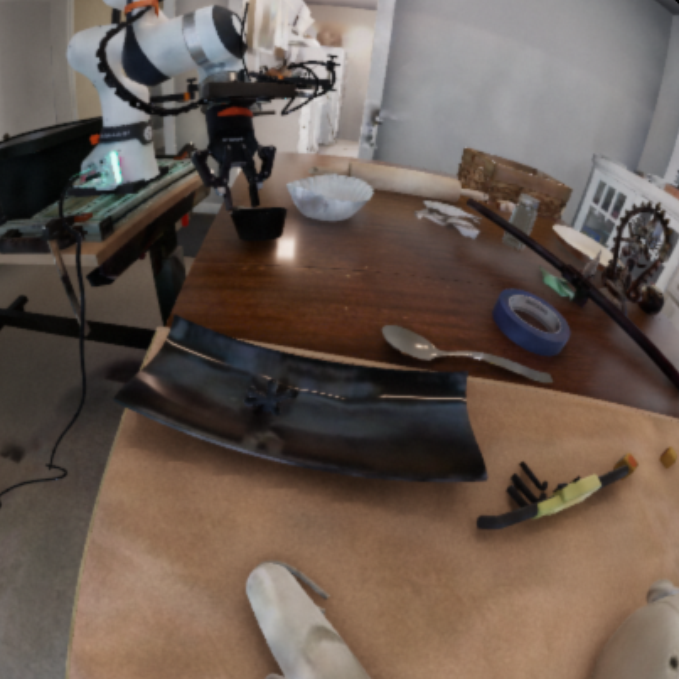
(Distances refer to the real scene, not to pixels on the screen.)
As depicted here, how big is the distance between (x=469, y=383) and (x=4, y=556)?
130.3cm

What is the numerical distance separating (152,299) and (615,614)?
1.88 meters

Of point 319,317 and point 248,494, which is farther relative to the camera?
point 319,317

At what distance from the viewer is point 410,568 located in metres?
0.19

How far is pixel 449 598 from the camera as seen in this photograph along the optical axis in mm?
177

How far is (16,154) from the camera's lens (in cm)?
45.6

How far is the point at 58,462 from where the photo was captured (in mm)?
866

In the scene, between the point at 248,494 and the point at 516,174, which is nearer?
the point at 248,494

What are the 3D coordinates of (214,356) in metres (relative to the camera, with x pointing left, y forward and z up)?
(0.104, 0.285, -0.014)

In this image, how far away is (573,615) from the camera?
16.3 cm

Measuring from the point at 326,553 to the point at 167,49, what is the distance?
0.60 m

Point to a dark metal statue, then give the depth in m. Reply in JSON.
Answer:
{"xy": [620, 299], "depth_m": 0.507}

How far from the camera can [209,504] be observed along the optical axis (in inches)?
8.06

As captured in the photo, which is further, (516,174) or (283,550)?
(516,174)

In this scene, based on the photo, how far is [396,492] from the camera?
0.23m

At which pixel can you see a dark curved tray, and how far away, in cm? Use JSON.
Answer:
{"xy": [204, 376], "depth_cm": 26.9}

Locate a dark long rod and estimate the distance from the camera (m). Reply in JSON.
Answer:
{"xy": [582, 282], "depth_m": 0.494}

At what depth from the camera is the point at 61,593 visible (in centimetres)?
56.9

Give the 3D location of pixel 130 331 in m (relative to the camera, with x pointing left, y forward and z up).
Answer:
(0.684, 1.025, 0.036)

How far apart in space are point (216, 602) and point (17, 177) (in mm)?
911

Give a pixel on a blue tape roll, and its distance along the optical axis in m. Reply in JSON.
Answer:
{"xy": [509, 322], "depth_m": 0.395}
